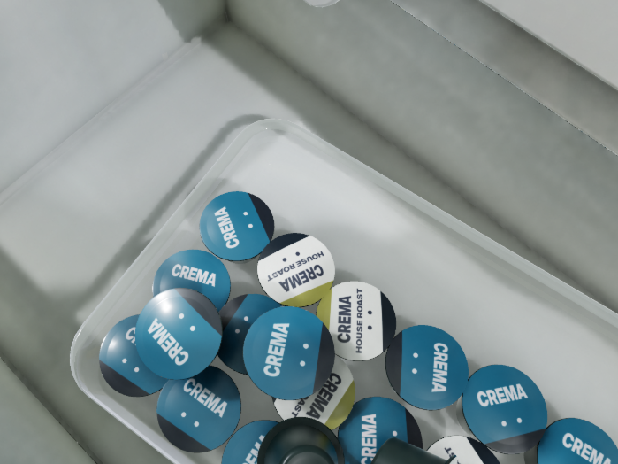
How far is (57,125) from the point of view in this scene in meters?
0.268

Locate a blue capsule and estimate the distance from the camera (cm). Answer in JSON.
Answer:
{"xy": [440, 363], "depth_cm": 22.4}

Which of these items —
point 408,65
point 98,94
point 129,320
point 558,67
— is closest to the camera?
point 558,67

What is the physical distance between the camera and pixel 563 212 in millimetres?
257

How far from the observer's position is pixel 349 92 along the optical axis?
30.4 centimetres

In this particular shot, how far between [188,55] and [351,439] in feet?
0.847

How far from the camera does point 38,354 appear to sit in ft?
0.773

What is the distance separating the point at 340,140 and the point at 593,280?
0.538ft

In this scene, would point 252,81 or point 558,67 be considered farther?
point 252,81

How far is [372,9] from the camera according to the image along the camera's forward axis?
246 mm

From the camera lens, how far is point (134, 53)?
284 millimetres

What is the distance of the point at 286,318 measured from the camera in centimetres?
20.0

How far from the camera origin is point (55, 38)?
23.3 cm

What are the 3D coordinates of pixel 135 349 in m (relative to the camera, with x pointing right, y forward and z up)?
(-0.083, 0.215, -0.056)

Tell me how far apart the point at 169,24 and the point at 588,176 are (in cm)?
24.7

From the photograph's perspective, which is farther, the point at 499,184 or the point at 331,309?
the point at 499,184

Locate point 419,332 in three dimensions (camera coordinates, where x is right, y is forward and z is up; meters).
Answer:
(0.052, 0.229, -0.048)

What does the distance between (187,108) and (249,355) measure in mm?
179
